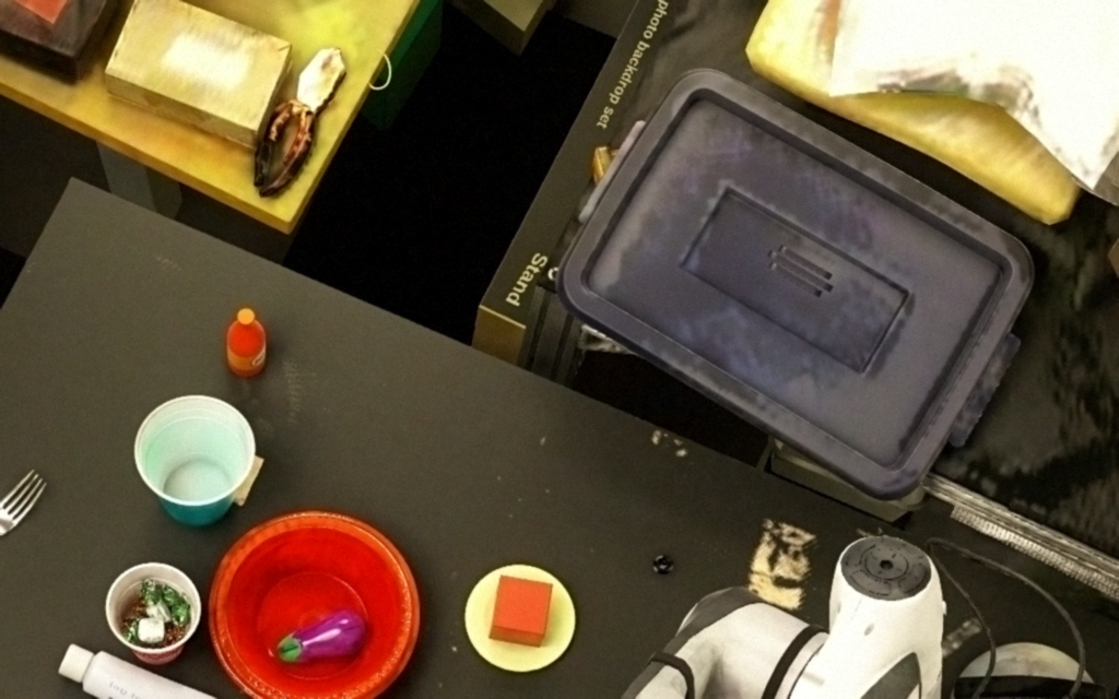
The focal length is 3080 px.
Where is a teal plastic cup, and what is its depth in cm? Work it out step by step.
Pixel: (195, 440)
Endpoints: (163, 505), (222, 400)
Apparent size = sqrt((222 - 163)^2 + (505 - 400)^2) = 120 px
Actual size: about 10.6 cm
Depth = focal length * actual size / apparent size = 3080 * 10.6 / 120 = 272.1 cm
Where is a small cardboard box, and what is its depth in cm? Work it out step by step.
Pixel: (198, 57)
Endpoints: (119, 38), (278, 98)
Apparent size = sqrt((278 - 119)^2 + (98 - 38)^2) = 170 px
Actual size: about 15.3 cm
Depth = focal length * actual size / apparent size = 3080 * 15.3 / 170 = 277.2 cm
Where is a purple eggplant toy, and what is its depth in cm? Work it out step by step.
Pixel: (349, 637)
Endpoints: (282, 660), (363, 623)
Apparent size = sqrt((363 - 282)^2 + (660 - 623)^2) = 89 px
Actual size: about 7.6 cm
Depth = focal length * actual size / apparent size = 3080 * 7.6 / 89 = 263.0 cm
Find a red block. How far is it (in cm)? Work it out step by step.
Pixel: (528, 618)
Endpoints: (515, 643), (526, 579)
Apparent size = sqrt((526 - 515)^2 + (643 - 579)^2) = 65 px
Actual size: about 6.0 cm
Depth = focal length * actual size / apparent size = 3080 * 6.0 / 65 = 284.3 cm
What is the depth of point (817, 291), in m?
2.711
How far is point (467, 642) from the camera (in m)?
2.685
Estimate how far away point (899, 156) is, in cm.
280.3
